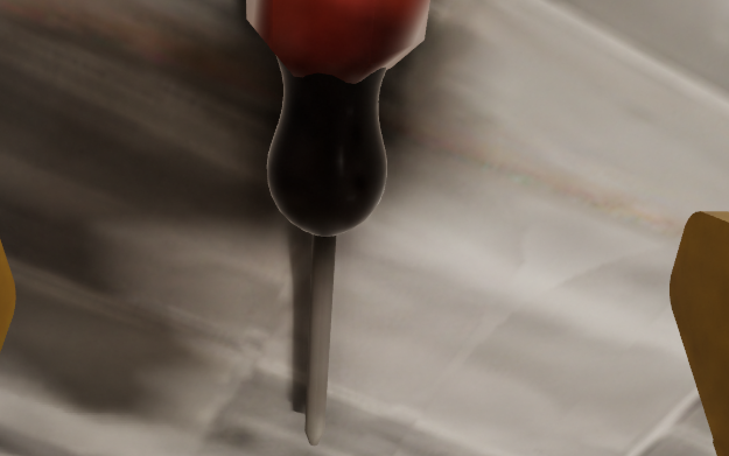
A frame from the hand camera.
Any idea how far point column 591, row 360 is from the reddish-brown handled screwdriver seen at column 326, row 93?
About 0.132 m
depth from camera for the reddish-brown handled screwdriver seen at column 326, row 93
About 0.161 m
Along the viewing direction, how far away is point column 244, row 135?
About 0.198 m
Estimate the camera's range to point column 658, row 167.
About 0.202 m
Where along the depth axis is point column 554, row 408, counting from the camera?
About 0.252 m
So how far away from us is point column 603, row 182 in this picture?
About 0.205 m
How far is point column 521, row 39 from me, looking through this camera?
About 0.183 m
